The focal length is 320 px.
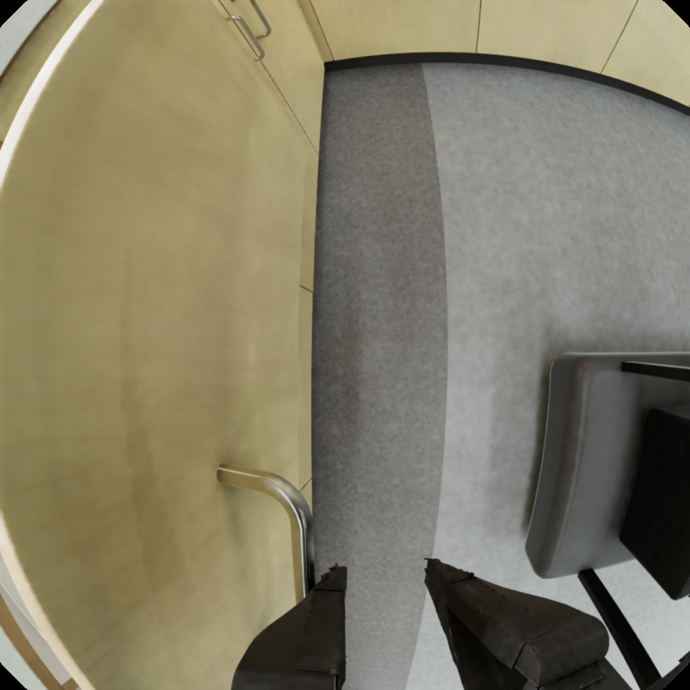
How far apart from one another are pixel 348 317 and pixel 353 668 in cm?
136.9

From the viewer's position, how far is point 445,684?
2.440ft

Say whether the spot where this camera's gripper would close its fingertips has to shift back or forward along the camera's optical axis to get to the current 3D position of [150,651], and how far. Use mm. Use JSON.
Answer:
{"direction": "back", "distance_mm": 57}

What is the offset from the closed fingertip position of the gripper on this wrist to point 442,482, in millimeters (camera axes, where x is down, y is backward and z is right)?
(282, -685, 246)

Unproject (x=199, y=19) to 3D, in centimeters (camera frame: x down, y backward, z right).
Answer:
(-11.2, -6.2, -5.0)

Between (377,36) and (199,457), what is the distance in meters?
1.10

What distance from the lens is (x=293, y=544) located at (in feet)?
0.30

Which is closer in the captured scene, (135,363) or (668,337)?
(135,363)

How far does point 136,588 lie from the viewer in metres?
0.05

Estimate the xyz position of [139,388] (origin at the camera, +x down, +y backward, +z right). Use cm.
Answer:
(1.1, -6.8, -5.1)

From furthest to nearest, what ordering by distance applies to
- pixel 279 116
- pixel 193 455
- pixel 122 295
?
pixel 279 116 > pixel 193 455 > pixel 122 295

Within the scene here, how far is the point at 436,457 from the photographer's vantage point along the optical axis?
79.8 centimetres

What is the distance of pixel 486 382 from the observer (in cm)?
77.3

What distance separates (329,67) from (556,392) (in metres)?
1.25

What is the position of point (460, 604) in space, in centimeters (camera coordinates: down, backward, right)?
(7.5, -6.8, 3.3)

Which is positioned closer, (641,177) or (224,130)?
(224,130)

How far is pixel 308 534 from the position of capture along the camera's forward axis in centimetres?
9.2

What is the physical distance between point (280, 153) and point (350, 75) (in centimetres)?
112.4

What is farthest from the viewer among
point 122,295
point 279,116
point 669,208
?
point 669,208

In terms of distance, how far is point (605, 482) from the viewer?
50.3 cm

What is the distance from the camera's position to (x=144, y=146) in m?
0.06

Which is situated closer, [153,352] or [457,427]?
[153,352]

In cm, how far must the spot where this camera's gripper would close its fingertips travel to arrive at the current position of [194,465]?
8.4

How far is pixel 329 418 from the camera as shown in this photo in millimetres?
864

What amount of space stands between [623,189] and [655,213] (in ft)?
0.48

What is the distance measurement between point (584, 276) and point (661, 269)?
0.33 meters

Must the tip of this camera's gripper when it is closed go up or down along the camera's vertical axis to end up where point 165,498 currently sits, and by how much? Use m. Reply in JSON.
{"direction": "up", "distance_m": 0.047}
